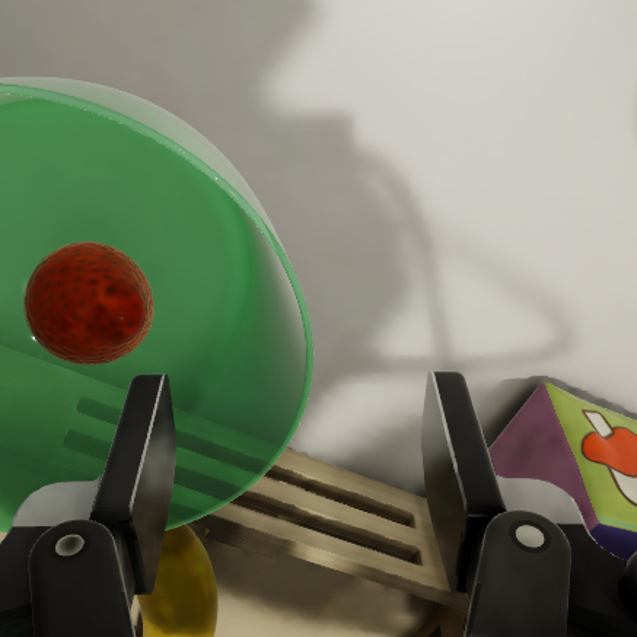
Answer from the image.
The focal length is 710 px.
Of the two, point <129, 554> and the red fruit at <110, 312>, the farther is the red fruit at <110, 312>.
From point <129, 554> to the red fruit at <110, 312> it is 124 millimetres.
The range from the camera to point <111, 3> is 224 millimetres.
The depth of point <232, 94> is 241 millimetres.
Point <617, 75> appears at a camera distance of 241 millimetres.
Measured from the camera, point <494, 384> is 313 millimetres away.
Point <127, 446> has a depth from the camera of 120 millimetres.
